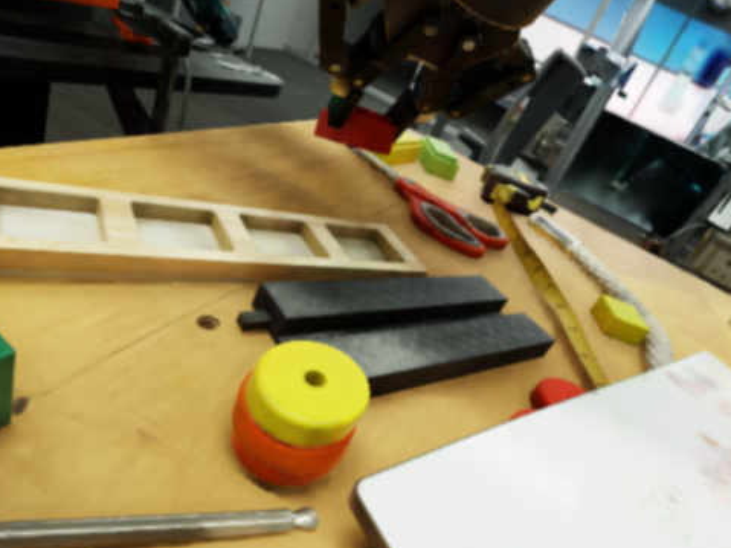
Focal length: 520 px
<question>What's the depth to the red block at pixel (360, 124) (mm)?</question>
<answer>317 millimeters</answer>
<question>please estimate depth for the surface at (157, 338)
Answer in mm.</question>
<answer>195 millimeters</answer>
<question>What's the distance to the yellow disc at pixel (283, 396) from the camera position (mm)?</question>
<answer>152 millimeters</answer>
